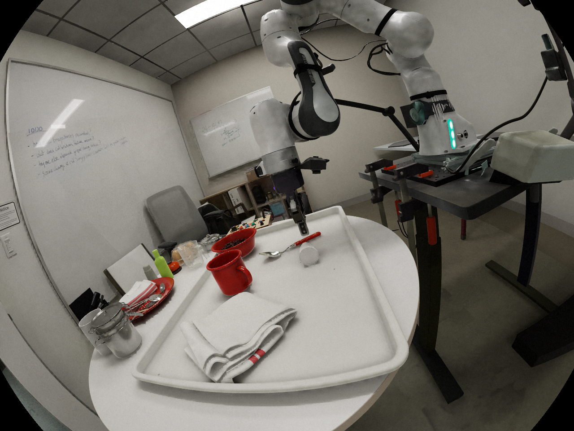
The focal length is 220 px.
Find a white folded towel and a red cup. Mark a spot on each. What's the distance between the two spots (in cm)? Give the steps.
White folded towel: pixel (233, 328), depth ~ 33.2 cm
Red cup: pixel (232, 283), depth ~ 47.6 cm
Offset across the image ~ 5.0 cm
Depth offset = 47.6 - 33.2 = 14.4 cm
Total distance = sqrt(offset across the image**2 + depth offset**2) = sqrt(5.0**2 + 14.4**2) = 15.2 cm
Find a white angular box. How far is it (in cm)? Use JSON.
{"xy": [533, 153], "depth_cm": 19.1}
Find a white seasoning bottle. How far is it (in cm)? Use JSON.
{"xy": [311, 256], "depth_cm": 50.7}
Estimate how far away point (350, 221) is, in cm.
69.3
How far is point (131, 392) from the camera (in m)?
0.241
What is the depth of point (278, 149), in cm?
49.0
